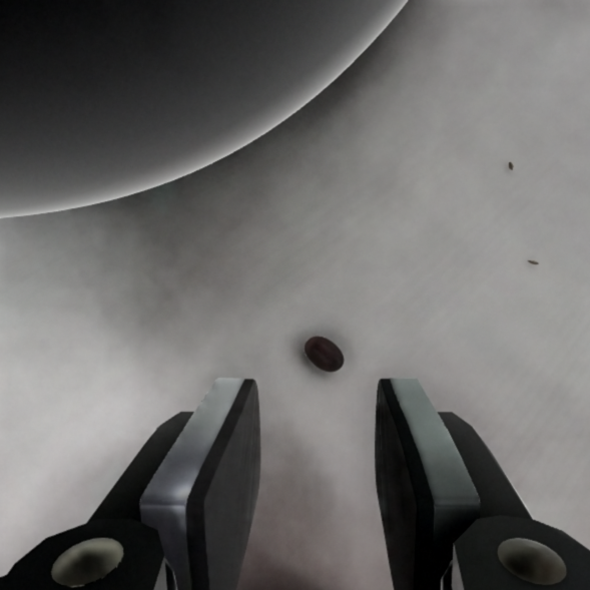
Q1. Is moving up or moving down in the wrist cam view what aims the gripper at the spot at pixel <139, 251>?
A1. up

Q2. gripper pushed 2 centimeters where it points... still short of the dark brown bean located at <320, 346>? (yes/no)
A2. yes

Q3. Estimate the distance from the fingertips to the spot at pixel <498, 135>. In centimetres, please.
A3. 8.6

